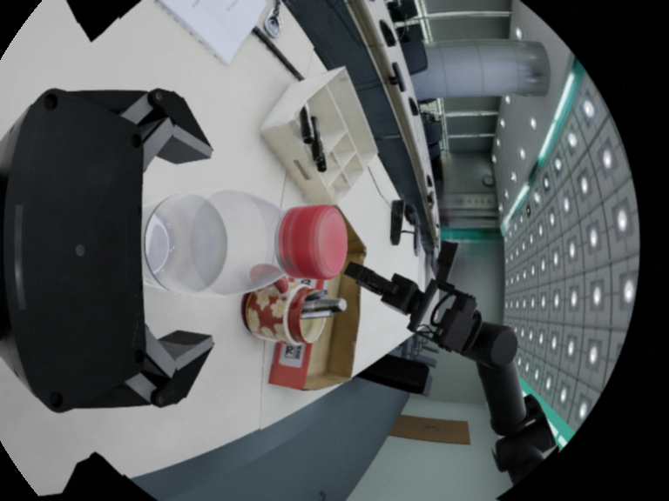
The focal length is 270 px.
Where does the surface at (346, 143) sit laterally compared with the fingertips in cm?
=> right by 7.5 cm
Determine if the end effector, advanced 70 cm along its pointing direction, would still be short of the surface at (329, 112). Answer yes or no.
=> no
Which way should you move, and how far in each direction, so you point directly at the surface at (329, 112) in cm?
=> right by 4.8 cm; up by 24.1 cm
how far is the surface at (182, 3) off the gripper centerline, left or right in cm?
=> left by 12.4 cm
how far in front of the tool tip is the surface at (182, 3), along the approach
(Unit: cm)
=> 3.8 cm
